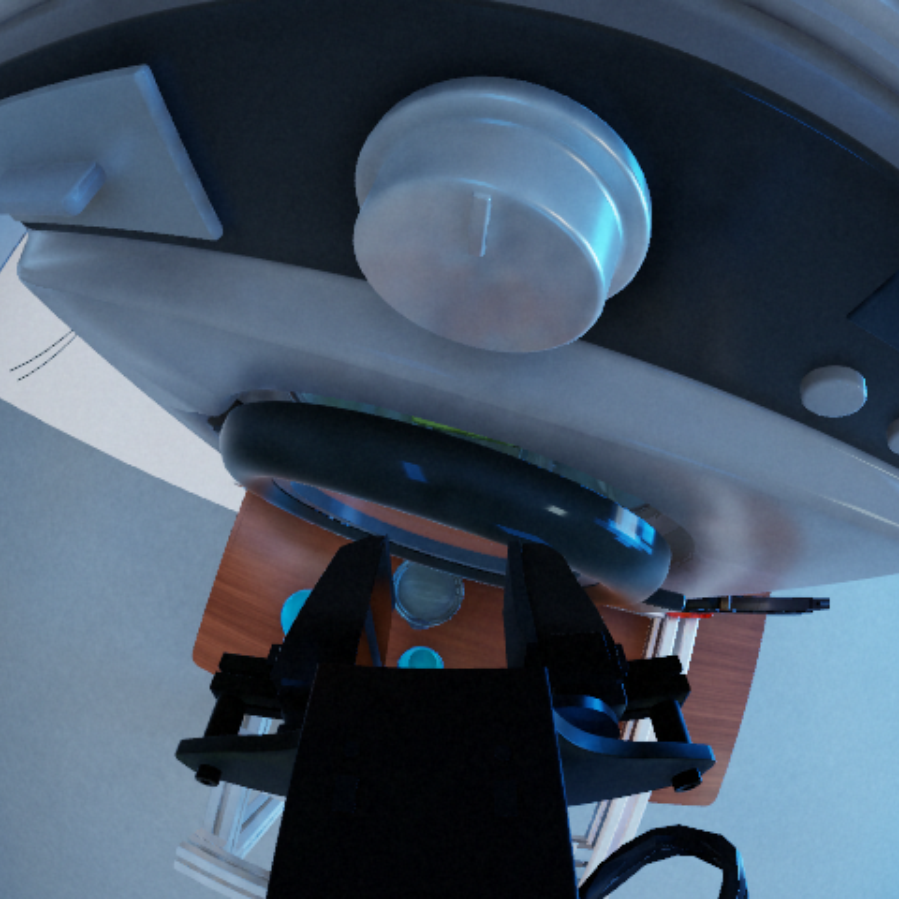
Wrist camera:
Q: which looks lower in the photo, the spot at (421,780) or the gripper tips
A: the spot at (421,780)
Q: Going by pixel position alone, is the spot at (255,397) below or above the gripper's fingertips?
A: above
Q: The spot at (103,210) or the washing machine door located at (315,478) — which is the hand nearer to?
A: washing machine door located at (315,478)
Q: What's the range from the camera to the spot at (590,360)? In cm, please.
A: 11.3
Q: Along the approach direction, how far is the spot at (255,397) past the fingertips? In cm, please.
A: 15.1
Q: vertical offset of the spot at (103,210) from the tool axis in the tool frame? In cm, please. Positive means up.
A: 10.0
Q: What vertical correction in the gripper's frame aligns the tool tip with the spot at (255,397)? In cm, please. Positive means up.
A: -1.0
